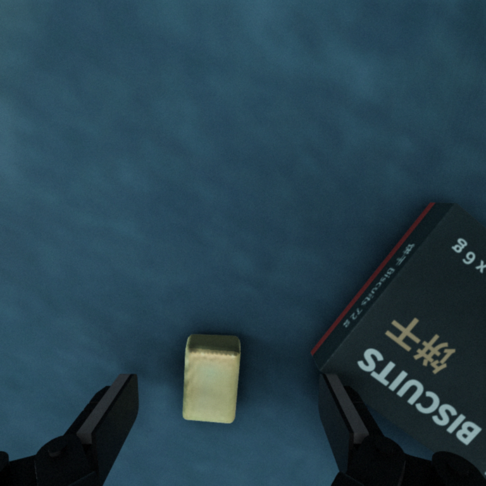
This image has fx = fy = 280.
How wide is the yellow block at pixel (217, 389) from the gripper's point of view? 2.6 cm
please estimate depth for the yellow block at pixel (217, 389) 13.3 cm
